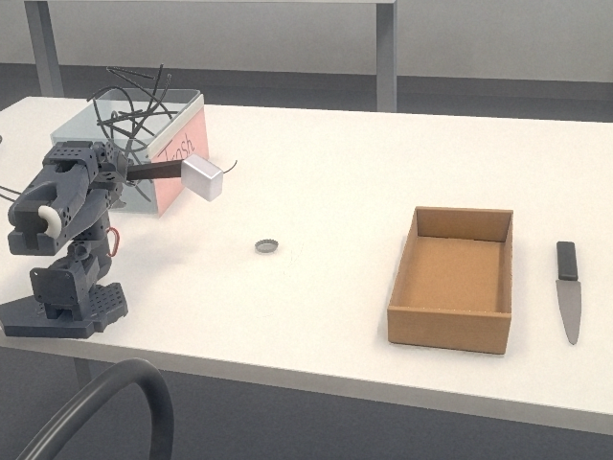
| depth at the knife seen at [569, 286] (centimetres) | 97.6 |
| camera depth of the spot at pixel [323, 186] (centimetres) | 127.0 |
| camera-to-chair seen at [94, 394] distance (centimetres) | 76.4 |
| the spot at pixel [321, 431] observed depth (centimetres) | 190.1 |
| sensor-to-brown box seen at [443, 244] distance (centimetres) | 107.6 |
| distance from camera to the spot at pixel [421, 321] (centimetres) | 86.9 |
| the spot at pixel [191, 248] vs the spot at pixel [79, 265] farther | spot at pixel [191, 248] |
